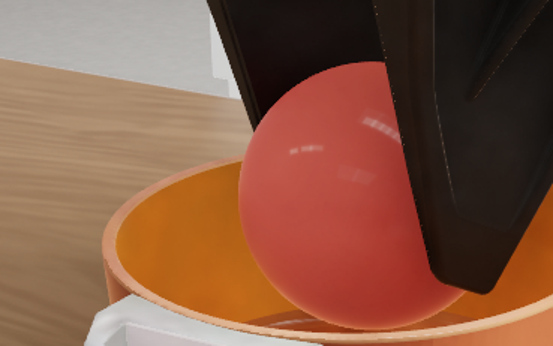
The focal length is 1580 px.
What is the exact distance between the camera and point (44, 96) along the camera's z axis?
1.543 feet

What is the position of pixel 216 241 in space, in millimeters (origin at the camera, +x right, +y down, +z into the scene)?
(-11, 13, 299)

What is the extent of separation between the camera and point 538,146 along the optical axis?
0.250 metres

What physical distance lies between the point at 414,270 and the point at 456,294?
0.014 meters

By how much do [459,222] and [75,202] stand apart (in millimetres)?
162

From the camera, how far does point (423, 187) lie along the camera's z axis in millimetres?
241

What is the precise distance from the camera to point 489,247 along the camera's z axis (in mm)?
252

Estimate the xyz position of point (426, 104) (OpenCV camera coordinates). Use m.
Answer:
(0.022, -0.010, 0.232)

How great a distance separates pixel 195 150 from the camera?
422 mm

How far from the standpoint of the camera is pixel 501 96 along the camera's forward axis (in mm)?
242

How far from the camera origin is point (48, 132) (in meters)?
0.440

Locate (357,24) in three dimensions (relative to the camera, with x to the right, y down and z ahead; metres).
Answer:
(0.015, -0.027, 0.288)

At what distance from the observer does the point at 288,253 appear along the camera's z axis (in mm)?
255

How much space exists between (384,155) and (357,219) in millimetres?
11

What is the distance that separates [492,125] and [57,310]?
12.4 cm

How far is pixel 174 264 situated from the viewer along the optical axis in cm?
29.1
